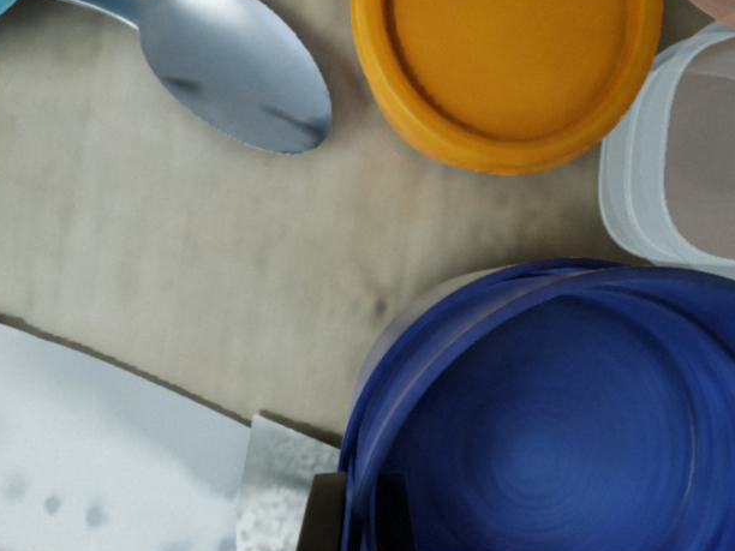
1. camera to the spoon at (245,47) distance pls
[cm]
15.3 centimetres
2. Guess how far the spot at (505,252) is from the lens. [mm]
169 millimetres
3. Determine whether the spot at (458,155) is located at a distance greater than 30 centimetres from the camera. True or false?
False
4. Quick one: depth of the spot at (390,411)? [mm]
94 millimetres
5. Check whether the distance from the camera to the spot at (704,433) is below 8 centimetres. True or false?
False
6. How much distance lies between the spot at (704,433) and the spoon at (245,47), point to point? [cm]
16.7 centimetres
